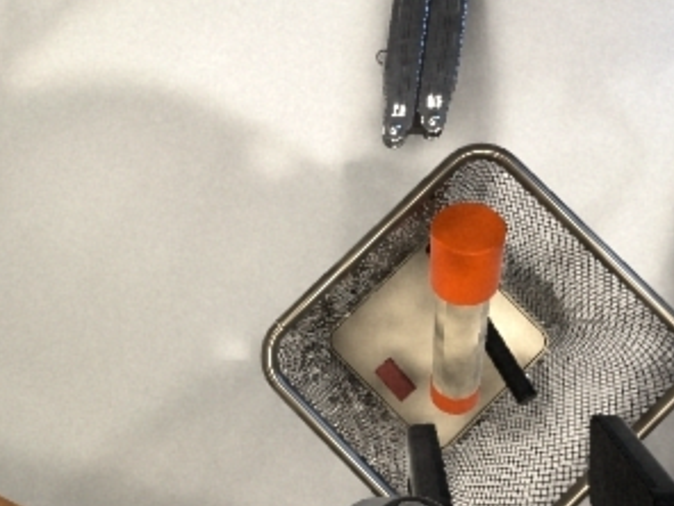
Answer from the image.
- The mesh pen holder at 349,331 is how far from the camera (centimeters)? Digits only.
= 32
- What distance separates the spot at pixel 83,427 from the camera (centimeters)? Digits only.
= 33
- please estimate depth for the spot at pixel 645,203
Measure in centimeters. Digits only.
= 32
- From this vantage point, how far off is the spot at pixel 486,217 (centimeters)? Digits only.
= 24
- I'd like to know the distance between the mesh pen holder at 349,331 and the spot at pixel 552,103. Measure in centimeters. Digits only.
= 13
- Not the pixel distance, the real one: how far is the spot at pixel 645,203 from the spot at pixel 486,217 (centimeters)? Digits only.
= 12
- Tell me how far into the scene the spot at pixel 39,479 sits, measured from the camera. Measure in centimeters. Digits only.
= 33
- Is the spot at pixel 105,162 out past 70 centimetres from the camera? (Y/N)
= N.
